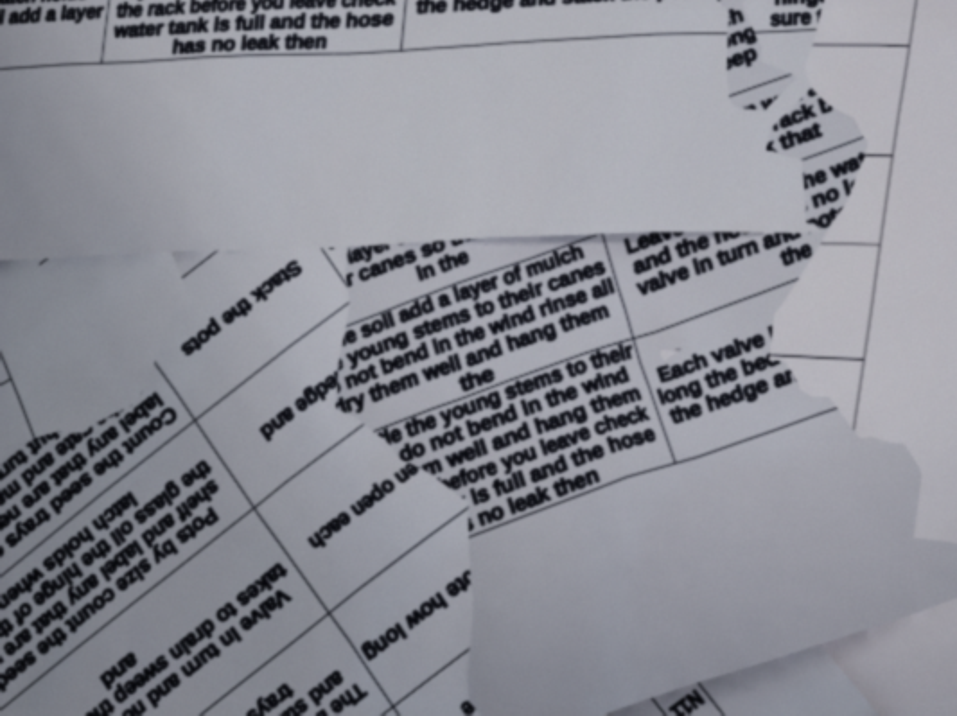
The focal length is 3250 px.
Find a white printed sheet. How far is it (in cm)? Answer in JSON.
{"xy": [701, 469], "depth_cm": 42.1}
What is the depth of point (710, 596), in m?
0.416
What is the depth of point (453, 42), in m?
0.445
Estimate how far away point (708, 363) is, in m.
0.426
